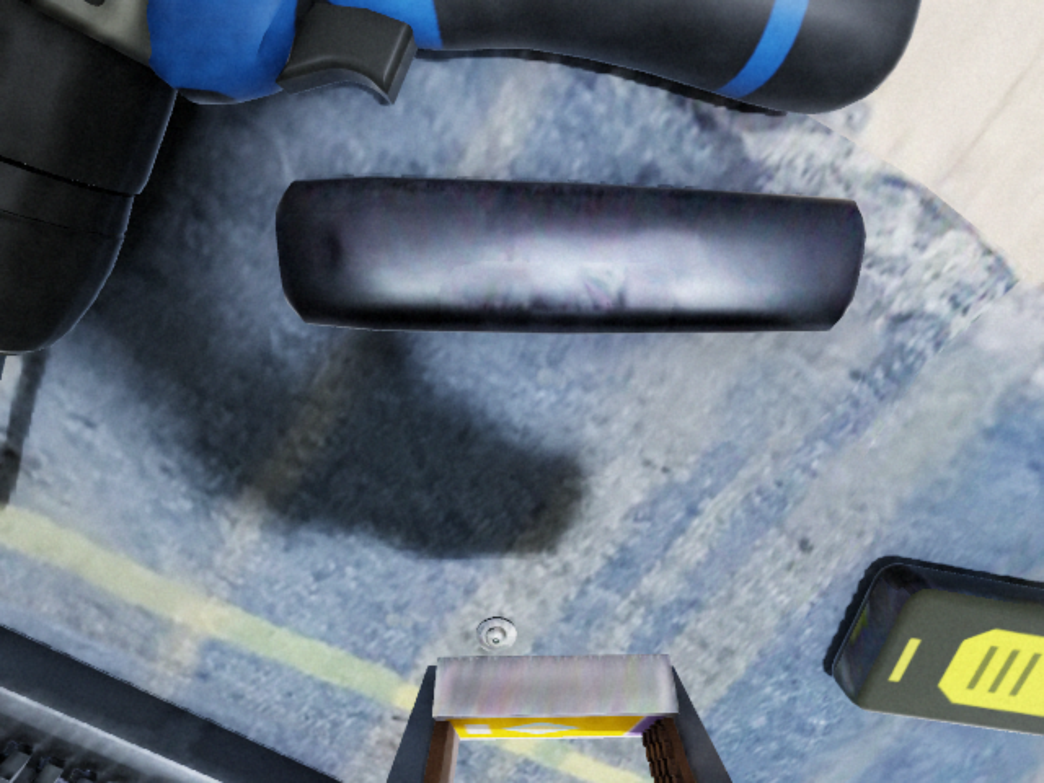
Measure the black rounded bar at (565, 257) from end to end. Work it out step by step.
Real size ≈ 17.2 cm
Opposite edges: (277, 250), (861, 265)
Apparent size = √((861 - 277)² + (265 - 250)²) = 584 px
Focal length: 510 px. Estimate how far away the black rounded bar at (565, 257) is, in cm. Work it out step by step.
Depth = focal length · real size / apparent size = 510 · 17.2 / 584 = 15.0 cm
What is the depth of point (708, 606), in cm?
21.0
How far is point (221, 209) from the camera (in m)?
0.157
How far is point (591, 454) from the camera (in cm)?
18.7
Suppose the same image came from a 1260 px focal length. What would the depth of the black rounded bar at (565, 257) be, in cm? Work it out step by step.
Depth = focal length · real size / apparent size = 1260 · 17.2 / 584 = 37.1 cm
